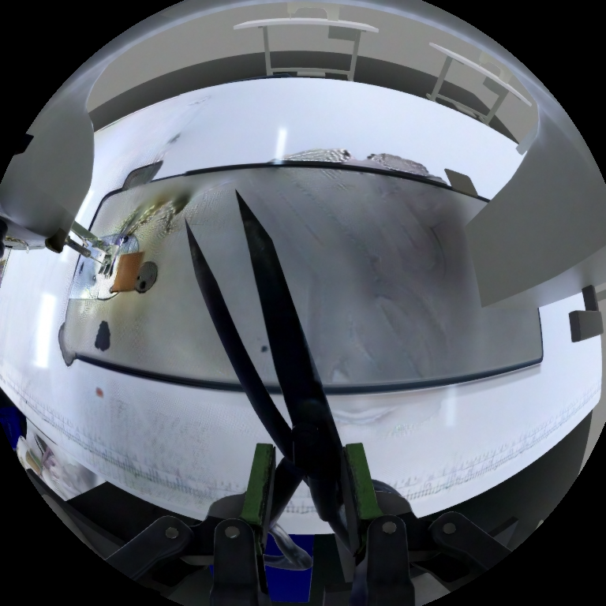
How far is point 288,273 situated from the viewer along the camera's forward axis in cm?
14.8

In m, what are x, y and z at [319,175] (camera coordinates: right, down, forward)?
(0.015, -0.110, 0.171)

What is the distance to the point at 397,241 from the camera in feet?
0.511

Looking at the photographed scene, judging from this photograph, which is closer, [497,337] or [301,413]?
[301,413]

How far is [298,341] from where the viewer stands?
8.9 centimetres

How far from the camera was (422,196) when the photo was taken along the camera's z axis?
0.170 meters

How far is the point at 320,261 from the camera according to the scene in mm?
150

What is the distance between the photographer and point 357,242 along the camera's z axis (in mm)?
155

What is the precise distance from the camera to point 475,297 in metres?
0.146

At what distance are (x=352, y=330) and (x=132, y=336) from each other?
6.30 inches

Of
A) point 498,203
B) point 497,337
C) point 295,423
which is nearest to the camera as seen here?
point 295,423

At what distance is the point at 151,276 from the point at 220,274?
2.40 inches

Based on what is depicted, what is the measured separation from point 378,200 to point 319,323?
0.376 feet

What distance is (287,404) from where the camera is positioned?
86 mm

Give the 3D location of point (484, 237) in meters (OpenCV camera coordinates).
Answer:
(0.147, -0.053, 0.134)

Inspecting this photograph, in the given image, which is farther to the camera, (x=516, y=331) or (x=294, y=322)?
(x=516, y=331)

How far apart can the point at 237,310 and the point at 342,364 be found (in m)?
0.075
